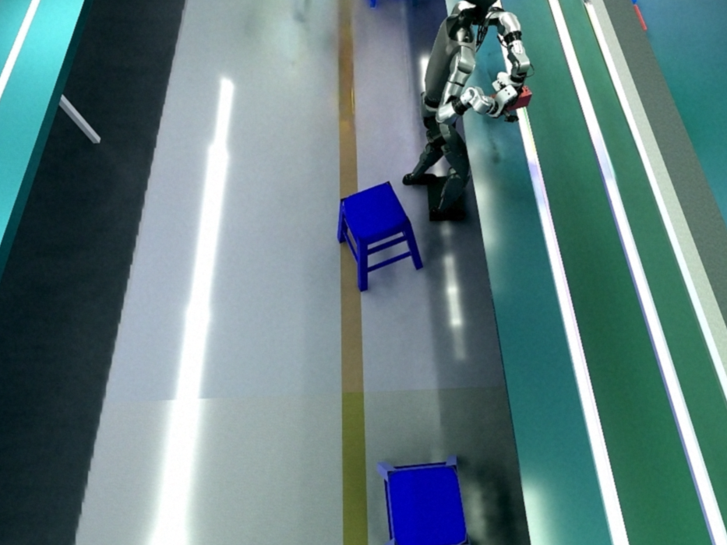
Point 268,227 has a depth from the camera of 2.8 meters.
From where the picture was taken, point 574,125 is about 2.0 meters away.
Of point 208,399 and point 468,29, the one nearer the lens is point 468,29.
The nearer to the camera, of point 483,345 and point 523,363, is point 523,363.
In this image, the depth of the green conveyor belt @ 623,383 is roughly 1.5 meters.
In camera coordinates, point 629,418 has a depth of 1.5 meters.
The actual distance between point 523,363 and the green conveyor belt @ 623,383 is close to 0.3 meters.
